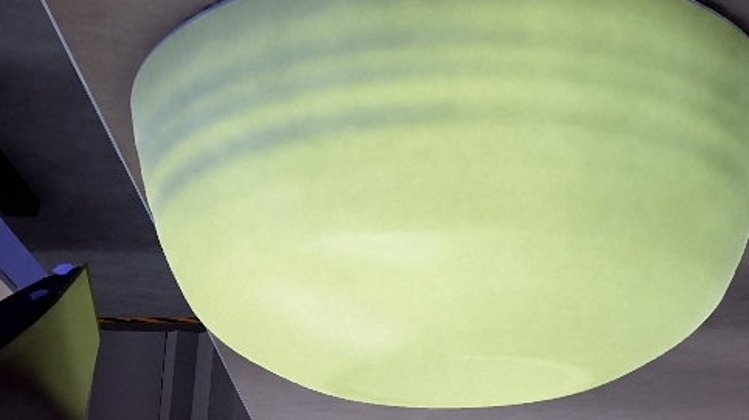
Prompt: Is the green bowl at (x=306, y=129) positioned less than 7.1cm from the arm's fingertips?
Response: Yes.

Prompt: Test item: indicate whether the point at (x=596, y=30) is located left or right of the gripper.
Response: My answer: right.

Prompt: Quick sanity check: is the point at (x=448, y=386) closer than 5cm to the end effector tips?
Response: No.

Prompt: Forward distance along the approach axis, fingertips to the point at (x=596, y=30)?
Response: The point at (x=596, y=30) is 4.9cm ahead.

